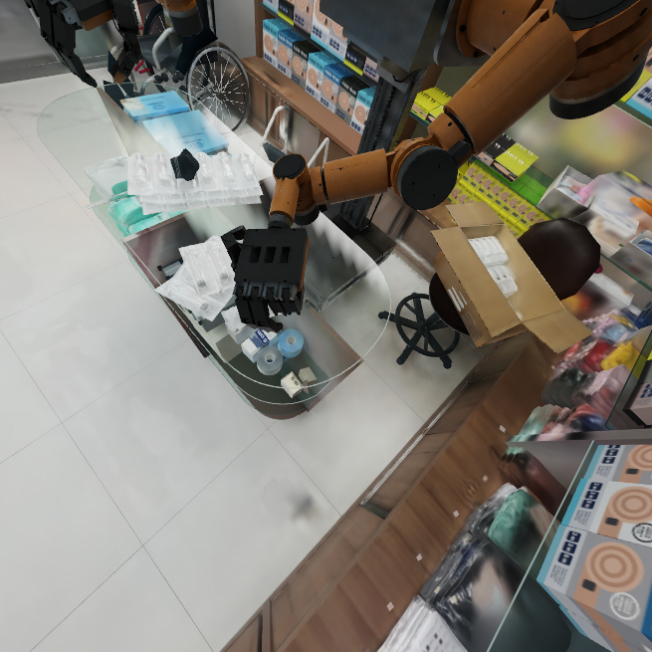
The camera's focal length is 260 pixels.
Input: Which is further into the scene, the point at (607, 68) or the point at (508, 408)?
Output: the point at (508, 408)
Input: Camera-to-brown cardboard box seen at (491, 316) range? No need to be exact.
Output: 98 cm
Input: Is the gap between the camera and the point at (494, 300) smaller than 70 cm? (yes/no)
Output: no
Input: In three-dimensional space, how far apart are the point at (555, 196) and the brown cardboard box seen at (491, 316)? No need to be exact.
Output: 85 cm
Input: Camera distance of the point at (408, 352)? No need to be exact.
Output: 163 cm
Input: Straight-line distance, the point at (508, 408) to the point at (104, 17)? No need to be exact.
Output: 177 cm
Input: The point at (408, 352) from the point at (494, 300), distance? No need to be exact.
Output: 68 cm
